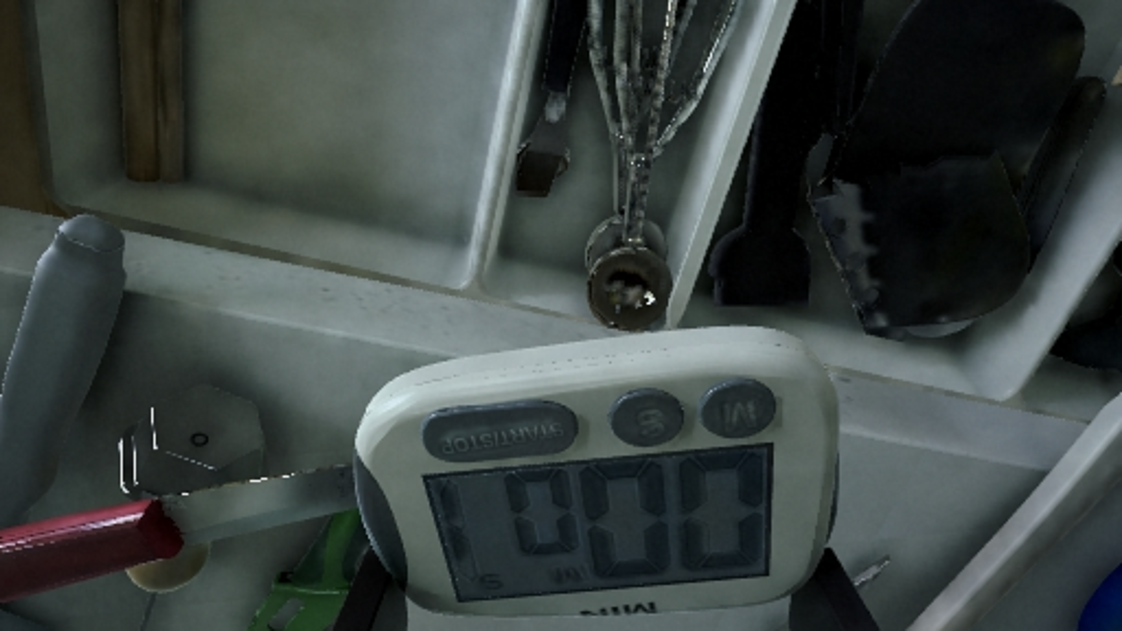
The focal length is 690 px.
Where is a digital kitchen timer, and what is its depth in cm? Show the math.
Location: (649, 513)
Opposite edges: (357, 494), (839, 459)
Size in the image = sqrt((839 - 357)^2 + (494 - 459)^2) = 483 px
True size: about 8.6 cm
Distance from the camera = focal length * true size / size in the image = 690 * 8.6 / 483 = 12.3 cm
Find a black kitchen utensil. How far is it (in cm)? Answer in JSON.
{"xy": [548, 163], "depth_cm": 33.7}
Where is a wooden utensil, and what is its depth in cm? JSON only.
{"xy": [132, 69], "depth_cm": 30.9}
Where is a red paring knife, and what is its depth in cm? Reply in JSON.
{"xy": [213, 518], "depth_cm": 14.7}
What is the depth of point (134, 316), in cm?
20.9
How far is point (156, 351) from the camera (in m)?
0.215
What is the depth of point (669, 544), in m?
0.132
